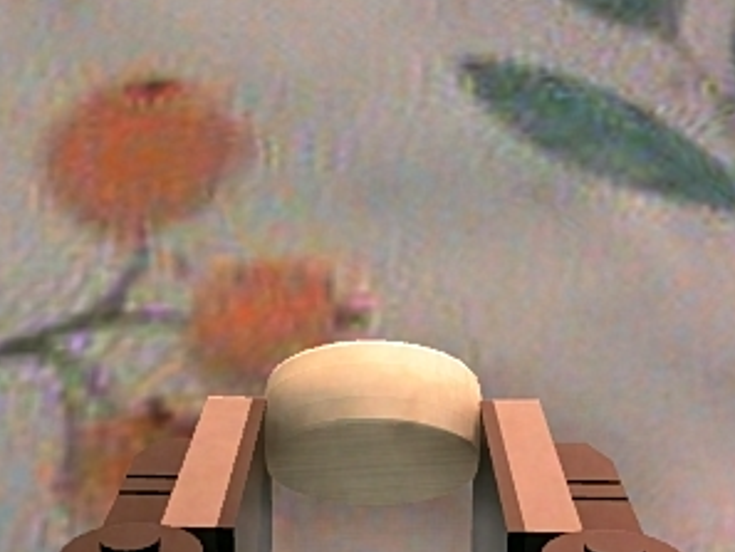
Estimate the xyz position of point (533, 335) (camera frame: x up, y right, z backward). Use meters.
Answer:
(-0.008, 0.022, -0.182)

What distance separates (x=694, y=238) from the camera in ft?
0.620

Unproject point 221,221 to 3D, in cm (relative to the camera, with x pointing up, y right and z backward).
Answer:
(0.7, -2.0, -19.1)

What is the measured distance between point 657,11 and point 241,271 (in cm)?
7.3

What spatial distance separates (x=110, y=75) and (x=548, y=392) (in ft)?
0.258

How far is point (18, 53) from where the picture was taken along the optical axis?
205 mm

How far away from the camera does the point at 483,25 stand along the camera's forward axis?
20.7 cm

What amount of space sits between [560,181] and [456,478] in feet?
0.175

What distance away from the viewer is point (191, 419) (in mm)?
177

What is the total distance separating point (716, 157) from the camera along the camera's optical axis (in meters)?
0.196

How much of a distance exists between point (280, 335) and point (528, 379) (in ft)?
0.107

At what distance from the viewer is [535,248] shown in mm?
189

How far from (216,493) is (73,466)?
0.049m

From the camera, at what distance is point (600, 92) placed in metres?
0.201

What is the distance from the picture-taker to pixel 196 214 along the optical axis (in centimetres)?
19.2

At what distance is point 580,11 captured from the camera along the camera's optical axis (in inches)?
8.21

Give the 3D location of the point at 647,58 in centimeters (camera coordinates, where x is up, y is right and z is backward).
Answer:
(3.1, 4.0, -20.4)
